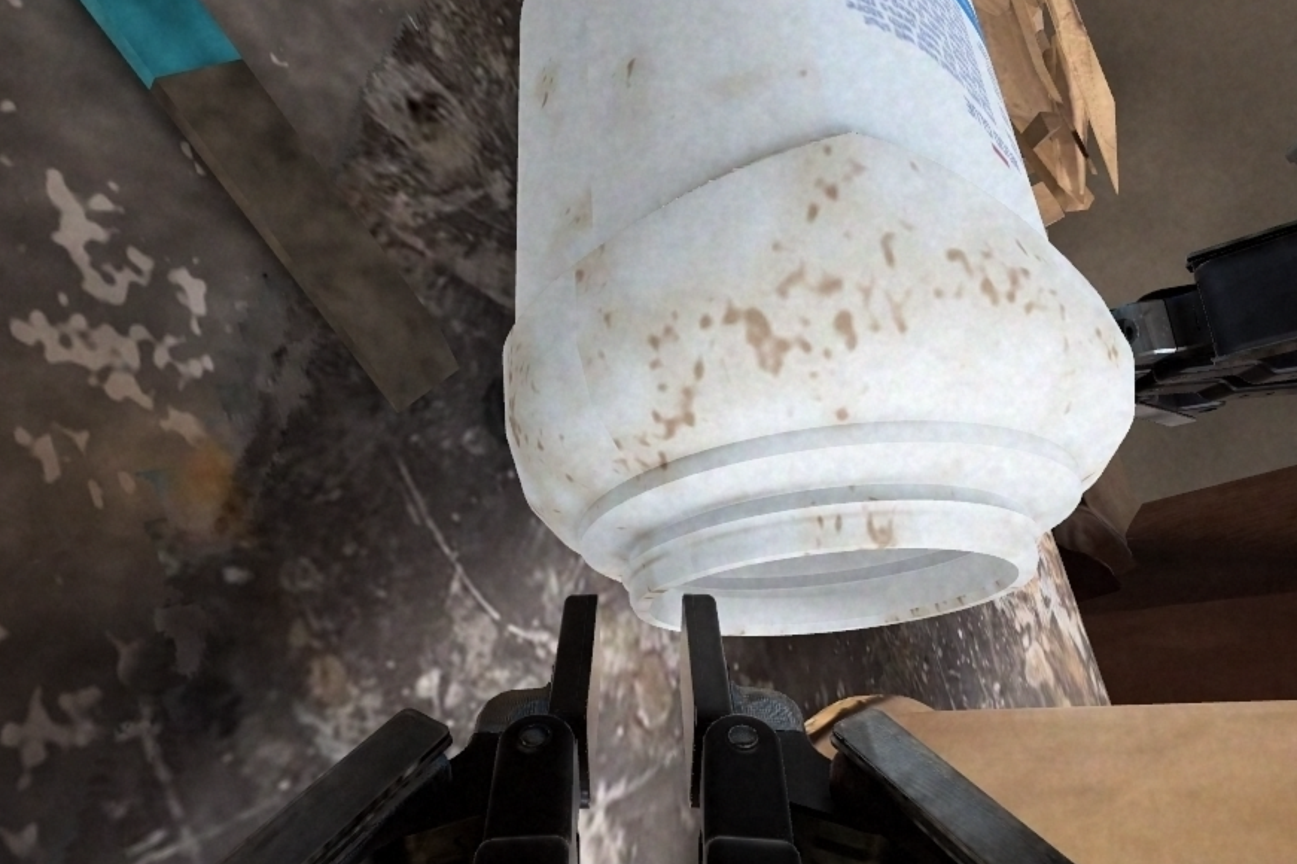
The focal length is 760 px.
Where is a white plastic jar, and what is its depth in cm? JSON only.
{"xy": [806, 391], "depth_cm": 11.6}
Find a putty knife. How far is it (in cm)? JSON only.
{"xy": [300, 188], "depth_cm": 16.1}
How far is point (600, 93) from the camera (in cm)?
15.5
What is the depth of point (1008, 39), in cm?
79.5
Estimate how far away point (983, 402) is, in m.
0.119
